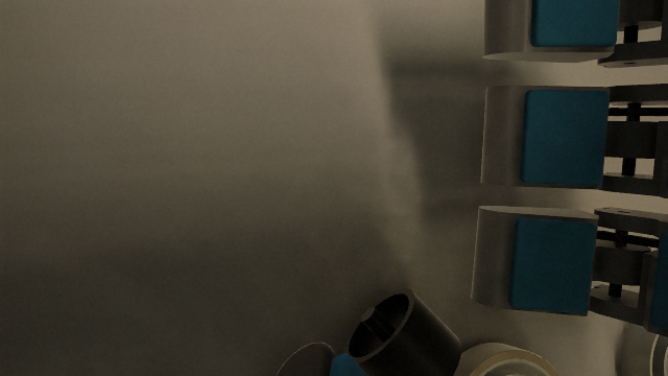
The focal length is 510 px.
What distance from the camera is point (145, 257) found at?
129mm

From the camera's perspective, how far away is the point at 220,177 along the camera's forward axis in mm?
137

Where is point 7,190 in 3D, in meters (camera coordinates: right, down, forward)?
(-0.077, 0.001, 0.121)

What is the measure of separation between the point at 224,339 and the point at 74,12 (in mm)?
92

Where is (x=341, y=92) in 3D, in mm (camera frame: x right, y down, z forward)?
(2, -28, 150)

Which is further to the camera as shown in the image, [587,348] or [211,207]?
[587,348]

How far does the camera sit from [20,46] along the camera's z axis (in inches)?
4.91

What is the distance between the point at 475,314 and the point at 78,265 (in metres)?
0.111

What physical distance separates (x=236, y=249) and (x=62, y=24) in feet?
0.234

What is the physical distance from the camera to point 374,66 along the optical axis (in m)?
0.154

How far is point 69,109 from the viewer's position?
0.127 m

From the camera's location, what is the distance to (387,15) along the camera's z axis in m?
0.157

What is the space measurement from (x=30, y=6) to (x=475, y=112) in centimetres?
12.7

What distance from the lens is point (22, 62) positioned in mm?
124

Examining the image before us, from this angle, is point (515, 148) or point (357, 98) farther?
point (357, 98)

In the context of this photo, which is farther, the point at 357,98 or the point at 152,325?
the point at 357,98

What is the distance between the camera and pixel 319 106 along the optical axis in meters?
0.147

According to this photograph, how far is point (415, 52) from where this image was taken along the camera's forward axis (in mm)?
159

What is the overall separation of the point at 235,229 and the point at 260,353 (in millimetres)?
33

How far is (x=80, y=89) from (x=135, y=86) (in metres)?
0.013

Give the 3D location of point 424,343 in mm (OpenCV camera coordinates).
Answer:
(22, 37, 123)
